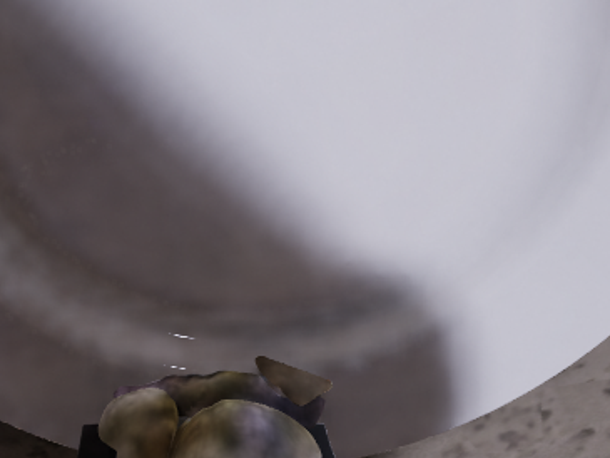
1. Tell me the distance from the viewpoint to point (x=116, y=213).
Approx. 20.2 centimetres
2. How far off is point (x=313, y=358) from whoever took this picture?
Approx. 22.4 centimetres
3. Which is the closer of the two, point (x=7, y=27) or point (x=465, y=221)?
Point (x=7, y=27)
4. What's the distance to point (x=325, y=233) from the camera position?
Approx. 21.4 centimetres
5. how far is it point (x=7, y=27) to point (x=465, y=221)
Approx. 11.9 centimetres
